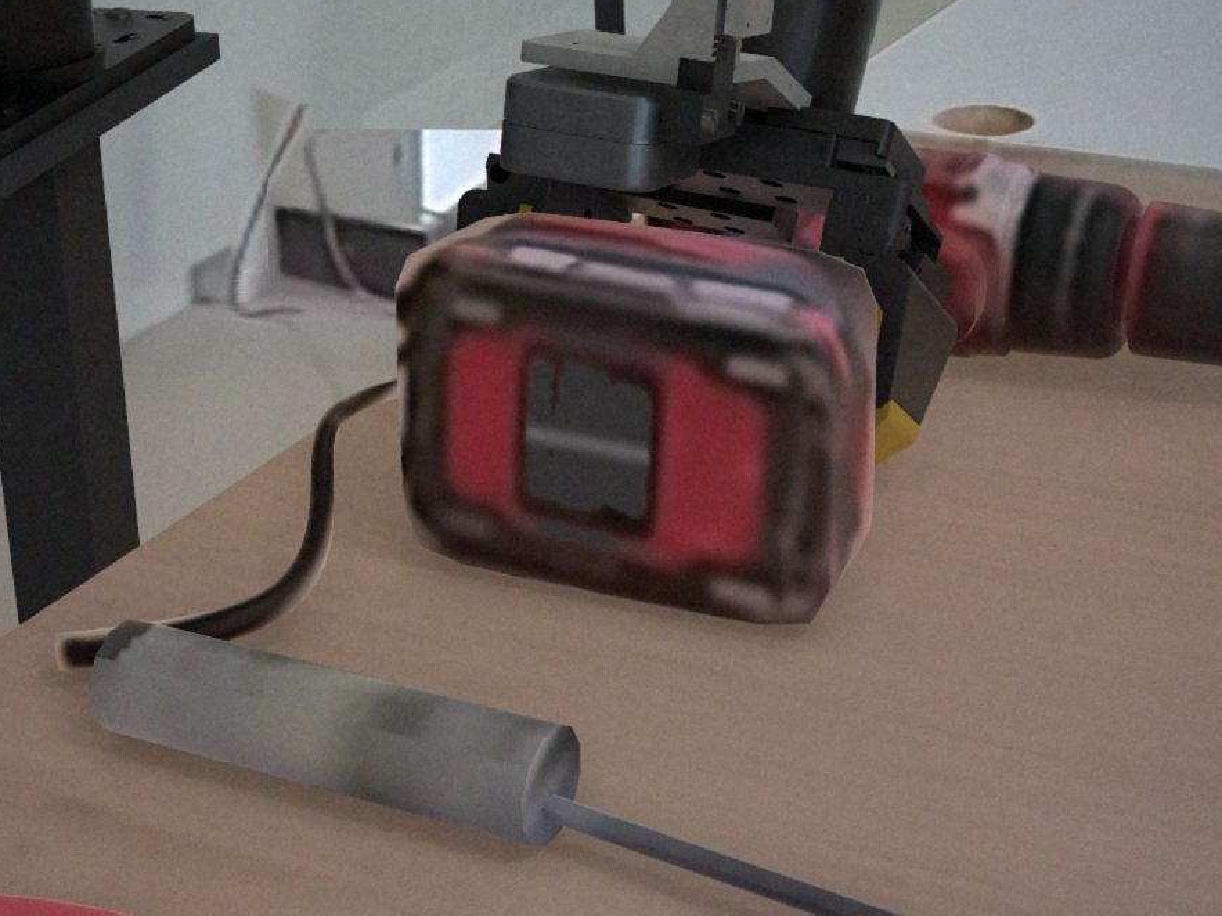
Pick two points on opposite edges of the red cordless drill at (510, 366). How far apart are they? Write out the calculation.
Real size: about 9.3 cm
Endpoints: (506, 216), (517, 578)
Size in pixels = sqrt((517 - 506)^2 + (578 - 216)^2) = 362 px
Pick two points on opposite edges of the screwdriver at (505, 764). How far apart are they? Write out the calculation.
Real size: about 2.6 cm
Endpoints: (488, 834), (518, 714)
Size in pixels = sqrt((518 - 488)^2 + (834 - 714)^2) = 124 px
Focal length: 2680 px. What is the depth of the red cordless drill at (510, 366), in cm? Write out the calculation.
Depth = focal length * real size / size in pixels = 2680 * 9.3 / 362 = 68.9 cm
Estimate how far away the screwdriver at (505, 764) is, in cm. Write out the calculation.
Depth = focal length * real size / size in pixels = 2680 * 2.6 / 124 = 56.2 cm
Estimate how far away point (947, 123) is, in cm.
99.3
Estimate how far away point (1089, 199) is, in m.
0.779
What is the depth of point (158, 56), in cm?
115.3
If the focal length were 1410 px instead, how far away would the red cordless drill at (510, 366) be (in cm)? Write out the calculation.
Depth = focal length * real size / size in pixels = 1410 * 9.3 / 362 = 36.2 cm
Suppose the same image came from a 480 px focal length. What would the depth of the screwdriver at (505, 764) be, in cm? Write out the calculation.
Depth = focal length * real size / size in pixels = 480 * 2.6 / 124 = 10.1 cm
